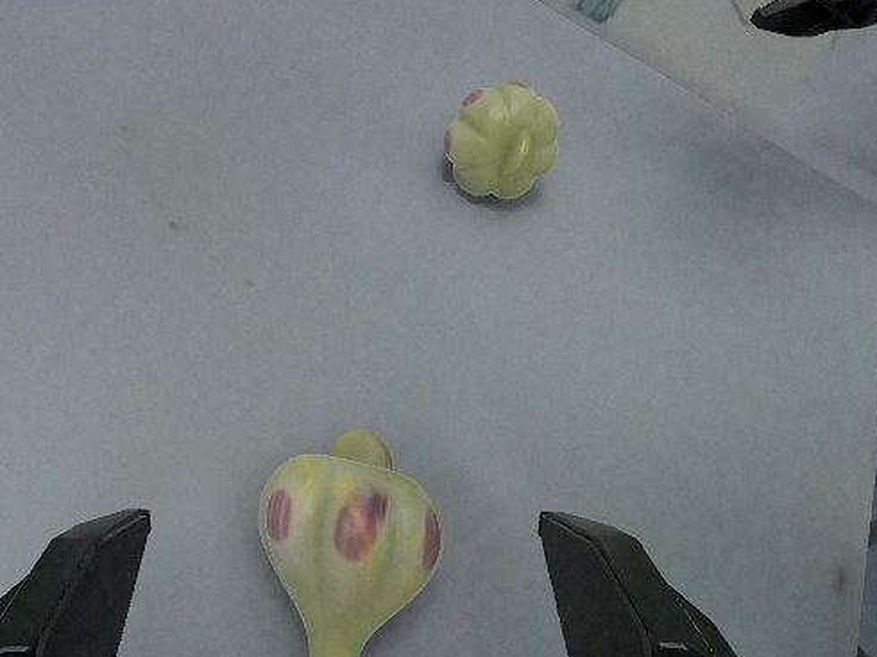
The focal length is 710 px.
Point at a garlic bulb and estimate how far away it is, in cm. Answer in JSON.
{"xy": [340, 539], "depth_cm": 19.9}
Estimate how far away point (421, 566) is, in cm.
20.9
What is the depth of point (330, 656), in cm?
21.4
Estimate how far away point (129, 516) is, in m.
0.14
